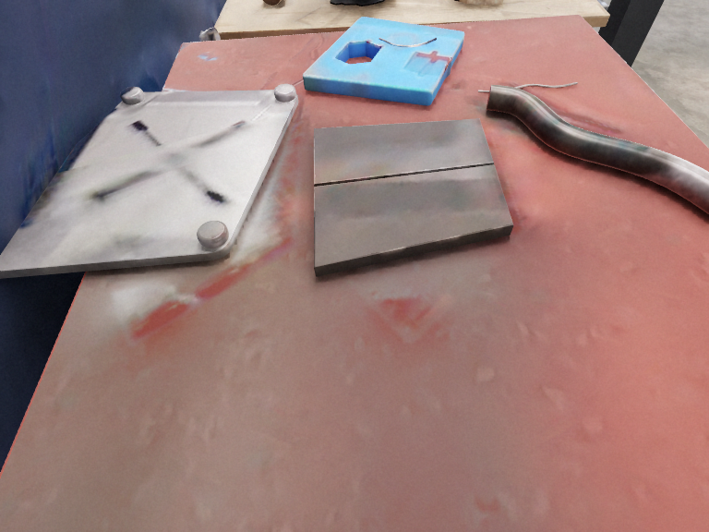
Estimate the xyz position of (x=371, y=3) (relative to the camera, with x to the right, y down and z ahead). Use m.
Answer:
(0.025, -0.388, 0.604)

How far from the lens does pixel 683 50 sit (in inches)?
70.55

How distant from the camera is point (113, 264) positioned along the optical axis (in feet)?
0.954

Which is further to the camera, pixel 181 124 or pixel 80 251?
pixel 181 124

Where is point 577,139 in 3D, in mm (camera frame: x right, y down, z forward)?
(182, -104, 335)

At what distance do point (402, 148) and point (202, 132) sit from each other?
0.609 ft

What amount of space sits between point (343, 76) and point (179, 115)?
0.167m

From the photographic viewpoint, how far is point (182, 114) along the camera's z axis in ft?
1.311

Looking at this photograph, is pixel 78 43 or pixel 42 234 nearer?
pixel 42 234

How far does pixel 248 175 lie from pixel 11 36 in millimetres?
198

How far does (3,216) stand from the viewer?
29.7 cm

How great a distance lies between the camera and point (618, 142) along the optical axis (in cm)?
32.5

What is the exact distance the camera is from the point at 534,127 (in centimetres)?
36.1

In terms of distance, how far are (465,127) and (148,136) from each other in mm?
290

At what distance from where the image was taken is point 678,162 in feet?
1.011

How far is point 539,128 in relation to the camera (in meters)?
0.355

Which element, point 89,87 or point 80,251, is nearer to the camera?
point 80,251
